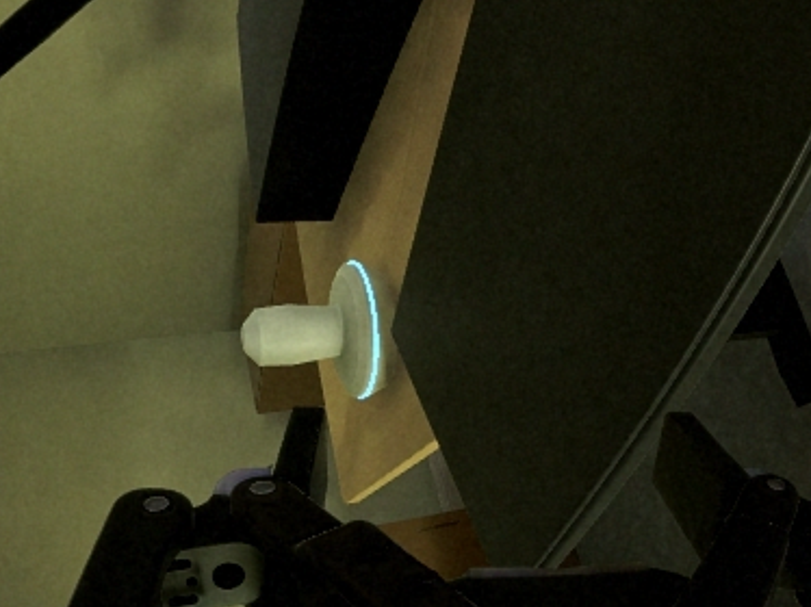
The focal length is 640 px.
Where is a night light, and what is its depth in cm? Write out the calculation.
Pixel: (265, 339)
Opposite edges: (310, 306), (356, 396)
Span in the image = √((356 − 310)² + (396 − 306)²) = 101 px
Physical span ≈ 9.1 cm
Distance from the camera = focal length × physical span / span in the image = 640 × 9.1 / 101 = 57.7 cm
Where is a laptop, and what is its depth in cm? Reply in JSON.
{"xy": [586, 185], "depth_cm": 25.3}
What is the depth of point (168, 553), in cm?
9.4
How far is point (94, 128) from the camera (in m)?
1.60
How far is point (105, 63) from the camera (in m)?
1.44
